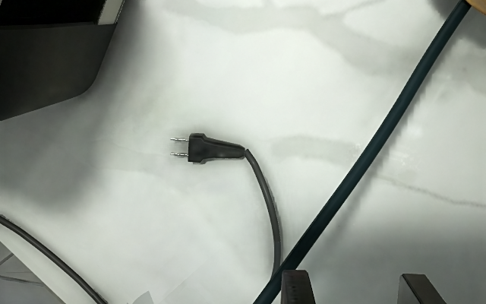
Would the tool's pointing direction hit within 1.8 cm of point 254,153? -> No.
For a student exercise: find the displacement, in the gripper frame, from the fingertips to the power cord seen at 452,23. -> Right 9.7 cm, then up 8.7 cm, then forward 20.5 cm.
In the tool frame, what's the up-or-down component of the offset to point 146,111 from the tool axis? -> Up 2.0 cm.
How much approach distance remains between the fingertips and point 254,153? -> Roughly 29.3 cm.
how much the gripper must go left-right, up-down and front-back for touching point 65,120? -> Left 18.6 cm, then up 1.1 cm, then forward 31.5 cm.
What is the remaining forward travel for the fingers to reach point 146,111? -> Roughly 30.5 cm.
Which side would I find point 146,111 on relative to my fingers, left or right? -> Left.
